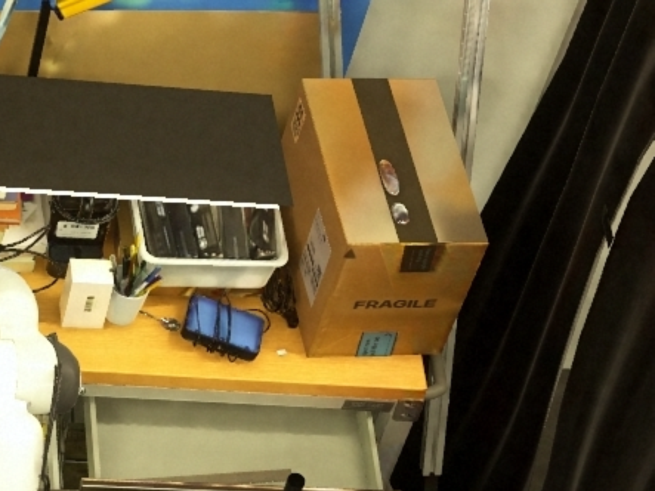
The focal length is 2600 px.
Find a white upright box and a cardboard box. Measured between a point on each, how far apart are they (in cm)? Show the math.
White upright box: pixel (92, 293), depth ≈ 449.8 cm
Cardboard box: pixel (413, 271), depth ≈ 447.6 cm
Gap in the image plane ≈ 55.3 cm
Depth gap = 449.8 - 447.6 = 2.2 cm
Straight-line distance = √(gap in the image plane² + depth gap²) = √(55.3² + 2.2²) = 55.3 cm
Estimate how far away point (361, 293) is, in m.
4.50
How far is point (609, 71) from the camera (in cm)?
459.5
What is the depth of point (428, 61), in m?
5.18
